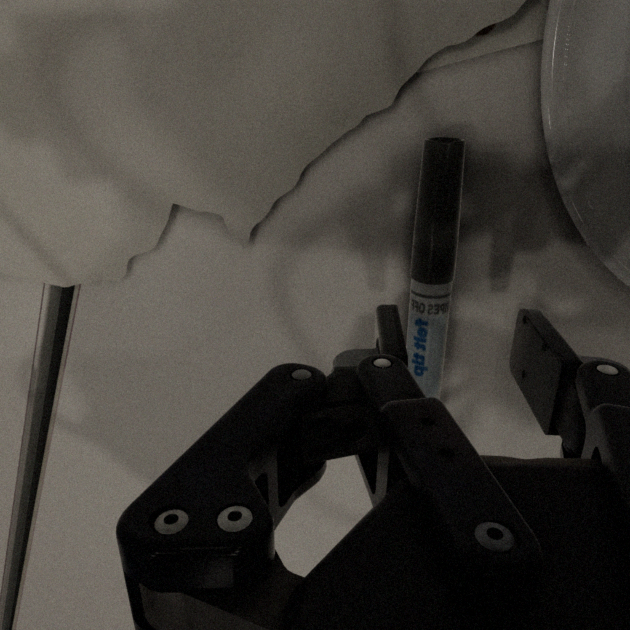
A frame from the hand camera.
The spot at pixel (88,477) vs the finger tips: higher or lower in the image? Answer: lower
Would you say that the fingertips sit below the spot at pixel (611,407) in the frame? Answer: no
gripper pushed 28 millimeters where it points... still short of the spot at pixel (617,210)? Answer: no
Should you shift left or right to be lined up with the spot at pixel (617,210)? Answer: right
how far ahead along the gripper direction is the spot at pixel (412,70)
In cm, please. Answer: 2.1 centimeters
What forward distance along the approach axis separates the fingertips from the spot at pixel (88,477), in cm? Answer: 2.8 centimeters
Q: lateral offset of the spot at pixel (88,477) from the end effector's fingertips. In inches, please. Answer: left 5.9 inches
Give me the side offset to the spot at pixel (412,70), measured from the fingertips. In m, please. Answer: left 0.016 meters
